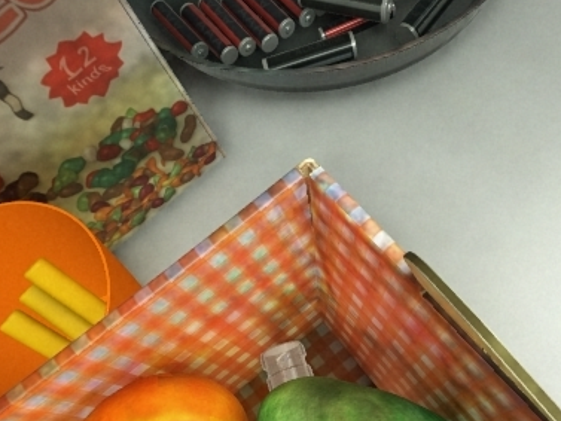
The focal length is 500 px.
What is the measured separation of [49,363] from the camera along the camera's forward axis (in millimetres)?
140

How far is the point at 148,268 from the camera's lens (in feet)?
0.844

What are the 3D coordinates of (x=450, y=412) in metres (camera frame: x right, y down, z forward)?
(0.056, 0.066, 0.152)

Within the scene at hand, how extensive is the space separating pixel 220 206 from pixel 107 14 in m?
0.106

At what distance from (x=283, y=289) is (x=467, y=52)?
6.84 inches

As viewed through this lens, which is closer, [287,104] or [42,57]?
[42,57]

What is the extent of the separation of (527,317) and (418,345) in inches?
3.63

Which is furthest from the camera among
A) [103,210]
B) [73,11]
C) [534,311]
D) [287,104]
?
[287,104]

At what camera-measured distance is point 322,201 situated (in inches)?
5.77

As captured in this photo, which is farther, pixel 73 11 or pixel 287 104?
pixel 287 104

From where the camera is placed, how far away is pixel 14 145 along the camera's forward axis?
0.190 metres

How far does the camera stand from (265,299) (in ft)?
0.584

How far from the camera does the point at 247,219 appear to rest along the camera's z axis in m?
0.144

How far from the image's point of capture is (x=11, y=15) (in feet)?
0.529

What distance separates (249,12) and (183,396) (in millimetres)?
217

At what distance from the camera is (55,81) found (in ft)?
0.605

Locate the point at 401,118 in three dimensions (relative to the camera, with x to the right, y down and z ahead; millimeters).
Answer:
(64, -47, 261)

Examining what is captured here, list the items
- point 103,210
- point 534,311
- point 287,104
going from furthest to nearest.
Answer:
point 287,104 → point 103,210 → point 534,311

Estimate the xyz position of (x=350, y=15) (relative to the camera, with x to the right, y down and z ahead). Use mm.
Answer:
(38, -100, 269)

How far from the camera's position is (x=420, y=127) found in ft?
0.840

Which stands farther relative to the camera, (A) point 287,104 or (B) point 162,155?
(A) point 287,104

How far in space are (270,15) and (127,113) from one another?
11.5cm

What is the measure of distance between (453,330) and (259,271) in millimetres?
67
